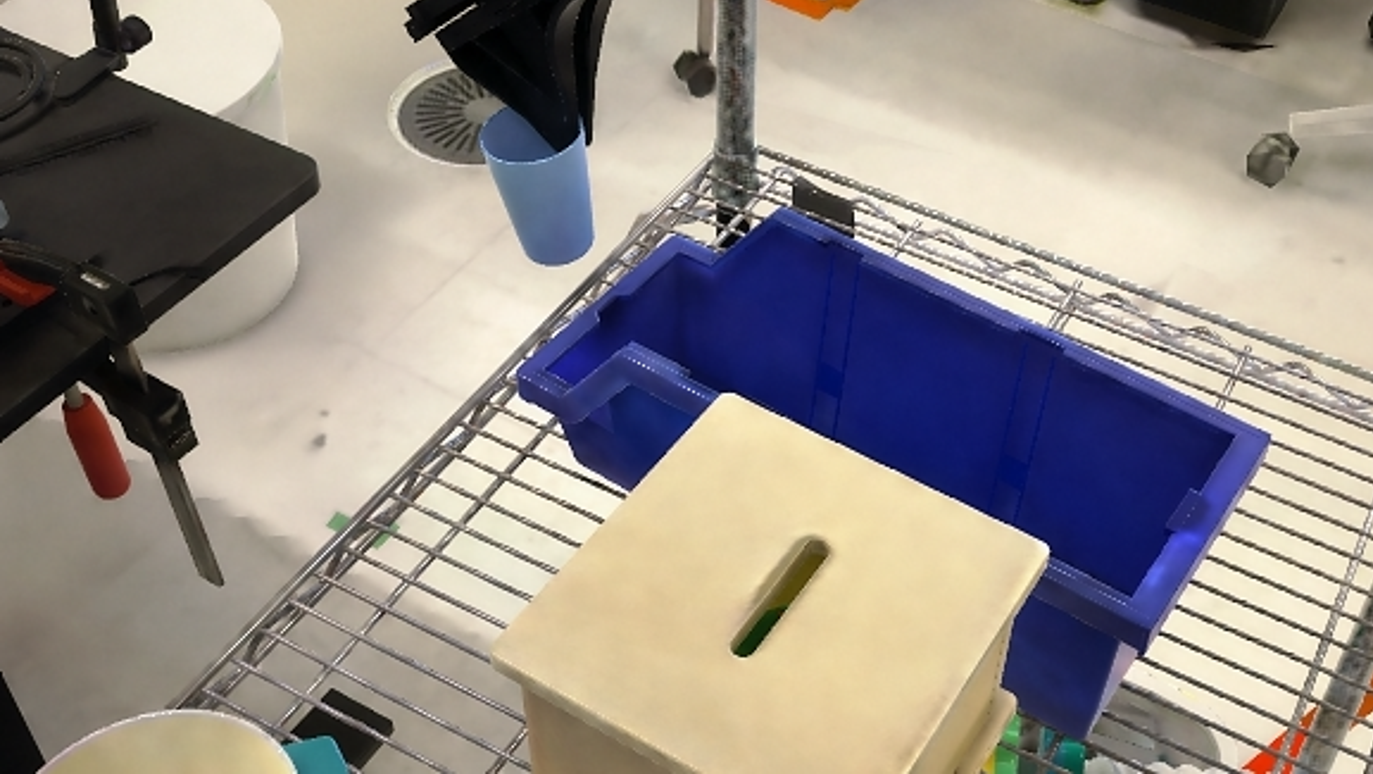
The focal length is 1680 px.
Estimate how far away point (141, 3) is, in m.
1.866
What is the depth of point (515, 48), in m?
0.787
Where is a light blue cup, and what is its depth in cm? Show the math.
Position in the image: (536, 196)
Endpoints: (498, 190), (590, 180)
Apparent size = sqrt((590 - 498)^2 + (190 - 180)^2) = 93 px
True size ≈ 4.4 cm
Distance = focal length * true size / apparent size = 1680 * 4.4 / 93 = 79.5 cm
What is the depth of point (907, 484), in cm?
65.2
